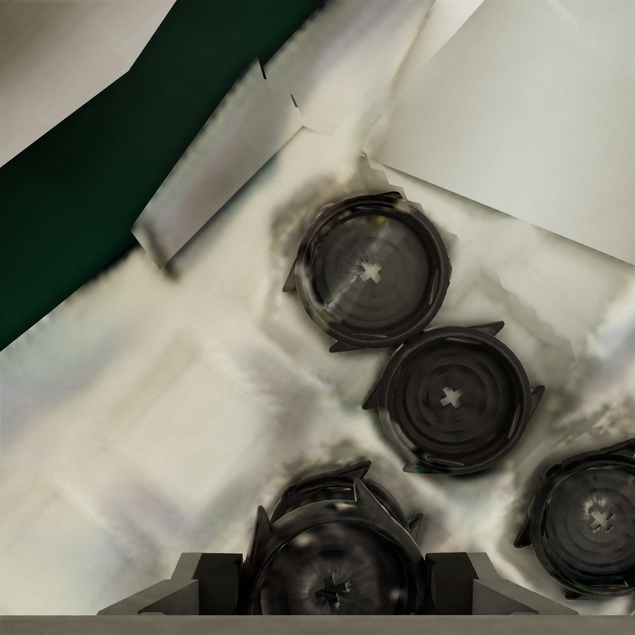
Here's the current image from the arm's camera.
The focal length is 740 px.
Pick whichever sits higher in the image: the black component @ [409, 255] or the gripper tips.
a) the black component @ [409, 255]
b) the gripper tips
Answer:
a
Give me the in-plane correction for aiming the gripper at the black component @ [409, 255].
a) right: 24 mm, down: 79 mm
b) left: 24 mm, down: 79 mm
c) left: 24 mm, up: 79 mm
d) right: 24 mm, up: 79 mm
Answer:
d
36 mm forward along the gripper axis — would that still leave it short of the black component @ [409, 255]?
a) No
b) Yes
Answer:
b
